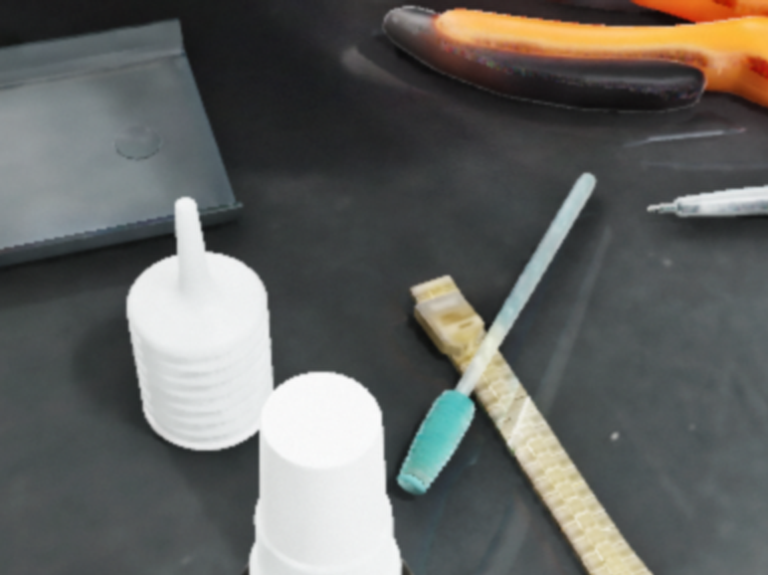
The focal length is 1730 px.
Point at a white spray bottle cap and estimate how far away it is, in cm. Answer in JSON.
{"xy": [342, 433], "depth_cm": 25.3}
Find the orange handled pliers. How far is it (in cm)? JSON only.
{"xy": [604, 63], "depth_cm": 43.7}
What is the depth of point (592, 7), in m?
0.465
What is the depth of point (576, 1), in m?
0.463
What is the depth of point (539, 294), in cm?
40.9
